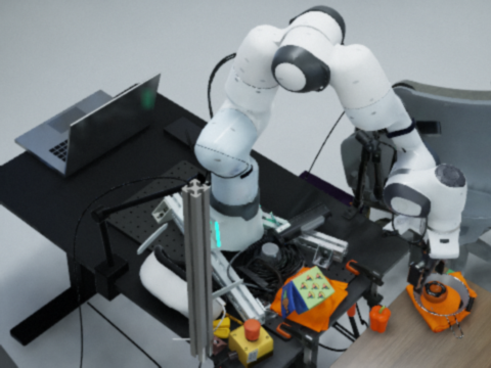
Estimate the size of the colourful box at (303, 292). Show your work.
True size ≈ 12.6 cm
Endpoints: (281, 307), (326, 278)
Apparent size = √((326 - 281)² + (307 - 278)²) = 54 px
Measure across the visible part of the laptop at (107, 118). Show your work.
True size ≈ 36.9 cm
Endpoints: (38, 159), (157, 90)
Apparent size = √((157 - 38)² + (159 - 90)²) = 138 px
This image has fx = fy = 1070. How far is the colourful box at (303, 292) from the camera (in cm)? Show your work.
Distance = focal length × true size / apparent size = 1070 × 12.6 / 54 = 249.7 cm
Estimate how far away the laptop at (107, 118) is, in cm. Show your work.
Distance = focal length × true size / apparent size = 1070 × 36.9 / 138 = 286.1 cm
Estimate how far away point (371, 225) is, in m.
2.78
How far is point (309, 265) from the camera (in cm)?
265.1
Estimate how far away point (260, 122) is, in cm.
241.1
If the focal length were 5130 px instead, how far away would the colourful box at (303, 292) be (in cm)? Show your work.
Distance = focal length × true size / apparent size = 5130 × 12.6 / 54 = 1197.0 cm
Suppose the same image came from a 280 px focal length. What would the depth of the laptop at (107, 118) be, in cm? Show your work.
Distance = focal length × true size / apparent size = 280 × 36.9 / 138 = 74.9 cm
